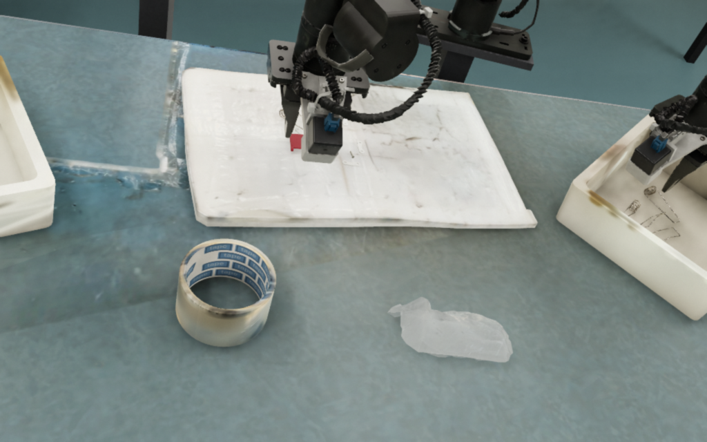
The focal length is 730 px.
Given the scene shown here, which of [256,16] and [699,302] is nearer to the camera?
[699,302]

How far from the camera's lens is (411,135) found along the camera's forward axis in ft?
3.00

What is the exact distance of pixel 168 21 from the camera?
1101mm

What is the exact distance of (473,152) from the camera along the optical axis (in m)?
0.92

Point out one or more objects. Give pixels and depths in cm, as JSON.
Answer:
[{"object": "small clear bag", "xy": [437, 341], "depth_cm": 69.7}]

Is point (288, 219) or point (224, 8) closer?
point (288, 219)

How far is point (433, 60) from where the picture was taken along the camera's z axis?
0.62m

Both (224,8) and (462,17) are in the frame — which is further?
(224,8)

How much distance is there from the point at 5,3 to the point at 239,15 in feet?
2.28

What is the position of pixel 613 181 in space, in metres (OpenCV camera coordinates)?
(0.340, -0.051, 0.957)

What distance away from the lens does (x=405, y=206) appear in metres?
0.82

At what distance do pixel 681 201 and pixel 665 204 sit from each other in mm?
29

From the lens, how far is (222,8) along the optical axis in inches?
94.24

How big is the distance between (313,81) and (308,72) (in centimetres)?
1.1

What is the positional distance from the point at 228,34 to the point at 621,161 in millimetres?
1611

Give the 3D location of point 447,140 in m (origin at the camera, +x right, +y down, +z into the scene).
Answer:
(0.119, -0.102, 0.928)

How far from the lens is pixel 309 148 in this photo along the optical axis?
2.301ft

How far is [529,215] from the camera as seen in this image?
867 millimetres
